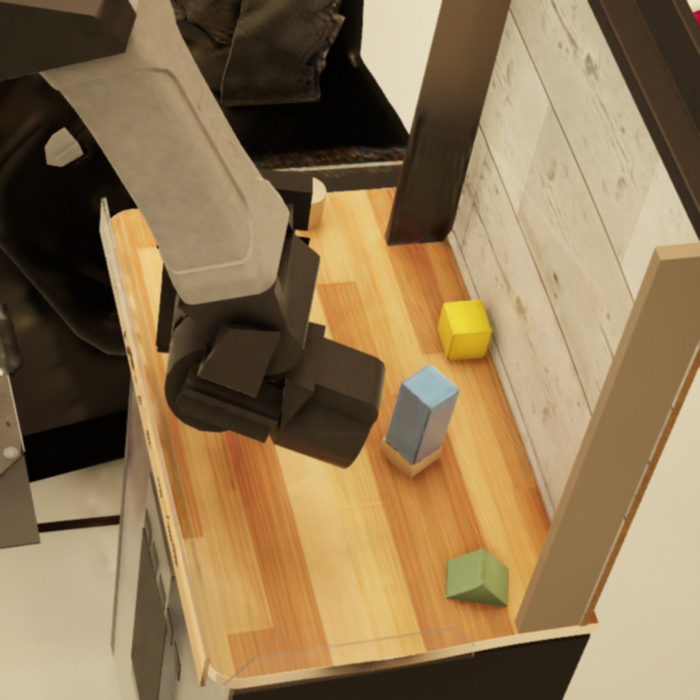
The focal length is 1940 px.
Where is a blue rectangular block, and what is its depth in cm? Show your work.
Position in the image: (434, 398)
Opposite edges: (394, 405), (449, 423)
Size in the image = sqrt((449 - 394)^2 + (423 - 405)^2) = 58 px
Physical size ≈ 4.0 cm
Depth = focal length * physical size / size in the image = 1940 * 4.0 / 58 = 133.8 cm
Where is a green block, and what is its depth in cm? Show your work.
Position in the image: (462, 576)
Opposite edges: (446, 574), (508, 578)
Size in the image = sqrt((508 - 446)^2 + (578 - 574)^2) = 62 px
Physical size ≈ 4.0 cm
Depth = focal length * physical size / size in the image = 1940 * 4.0 / 62 = 125.2 cm
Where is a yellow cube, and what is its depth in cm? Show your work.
Position in the image: (472, 339)
Opposite edges: (462, 300), (467, 359)
Size in the image = sqrt((467 - 462)^2 + (359 - 300)^2) = 59 px
Physical size ≈ 4.1 cm
Depth = focal length * physical size / size in the image = 1940 * 4.1 / 59 = 134.8 cm
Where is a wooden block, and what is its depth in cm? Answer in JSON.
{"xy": [413, 469], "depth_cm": 127.5}
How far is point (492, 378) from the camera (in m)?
1.35
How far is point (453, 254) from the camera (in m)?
1.42
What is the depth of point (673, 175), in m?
0.98
